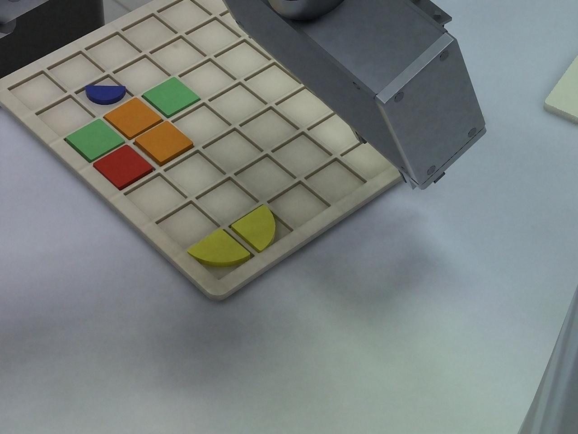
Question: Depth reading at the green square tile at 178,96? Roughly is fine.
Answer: 82 centimeters from the camera.

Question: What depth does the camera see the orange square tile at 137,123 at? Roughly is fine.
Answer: It's about 80 centimeters away.

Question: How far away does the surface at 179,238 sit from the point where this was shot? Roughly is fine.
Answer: Estimated at 75 centimeters.

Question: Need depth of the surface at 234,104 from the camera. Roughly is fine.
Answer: 82 centimeters or so.

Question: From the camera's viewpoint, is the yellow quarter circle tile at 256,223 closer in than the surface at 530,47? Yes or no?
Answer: yes

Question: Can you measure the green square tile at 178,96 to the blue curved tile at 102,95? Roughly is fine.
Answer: 5 centimeters

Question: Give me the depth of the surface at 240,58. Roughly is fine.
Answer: About 85 centimeters.

